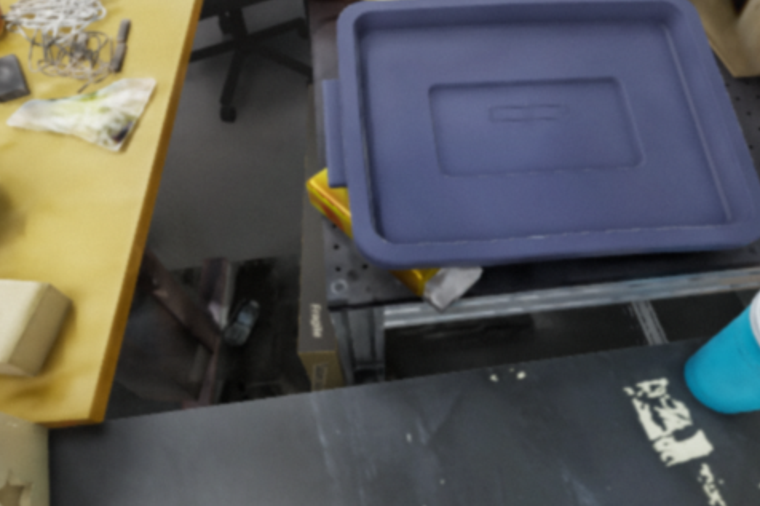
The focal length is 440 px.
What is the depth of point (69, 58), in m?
0.65
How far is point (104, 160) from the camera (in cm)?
55.9
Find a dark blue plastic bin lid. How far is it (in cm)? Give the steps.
Pixel: (601, 165)
Edge pixels: (326, 138), (735, 116)
Span in the image = √((735 - 326)² + (138 - 116)²) = 410 px
Real span ≈ 36.6 cm
Depth = focal length · real span / span in the image = 440 · 36.6 / 410 = 39.3 cm
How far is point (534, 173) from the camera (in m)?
0.39
